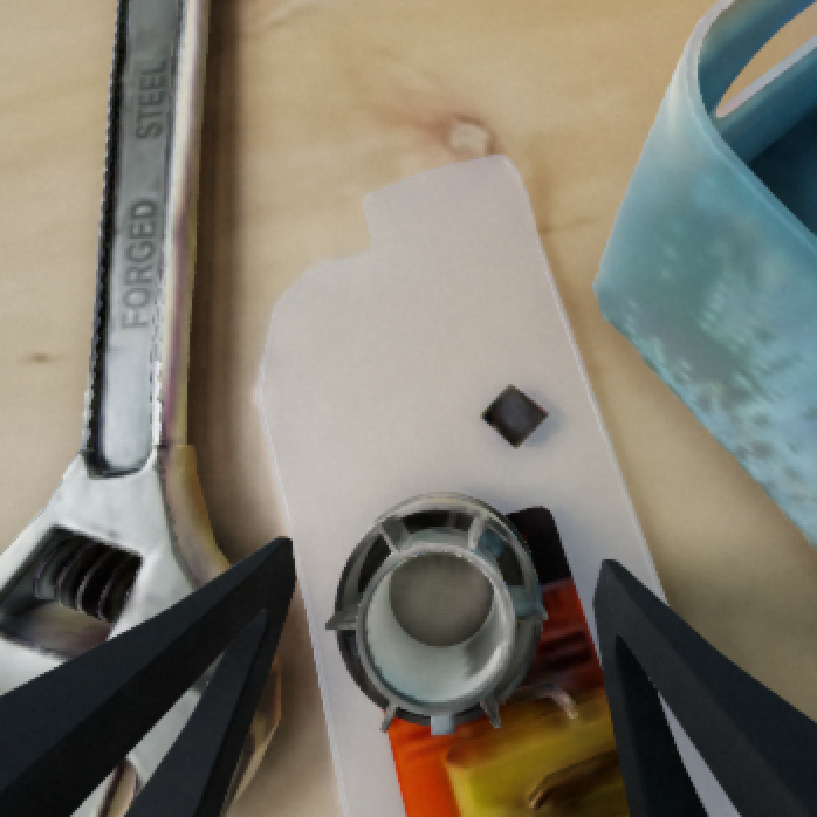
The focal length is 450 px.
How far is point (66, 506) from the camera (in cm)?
11.4
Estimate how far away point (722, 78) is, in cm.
7.9
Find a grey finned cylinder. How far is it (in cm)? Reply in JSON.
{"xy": [417, 598], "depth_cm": 11.8}
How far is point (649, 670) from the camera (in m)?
0.076
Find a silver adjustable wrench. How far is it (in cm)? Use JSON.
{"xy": [120, 513], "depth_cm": 11.3}
